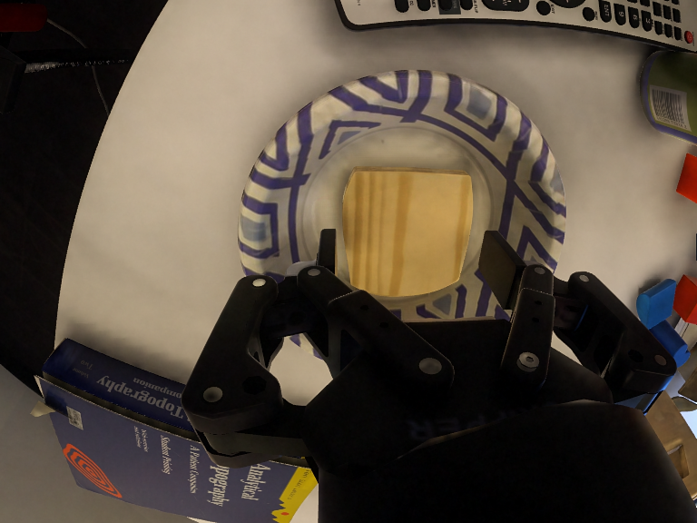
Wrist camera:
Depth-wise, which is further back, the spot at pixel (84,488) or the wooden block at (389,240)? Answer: the spot at pixel (84,488)
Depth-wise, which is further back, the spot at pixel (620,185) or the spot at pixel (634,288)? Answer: the spot at pixel (634,288)
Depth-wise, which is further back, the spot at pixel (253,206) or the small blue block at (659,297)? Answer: the small blue block at (659,297)
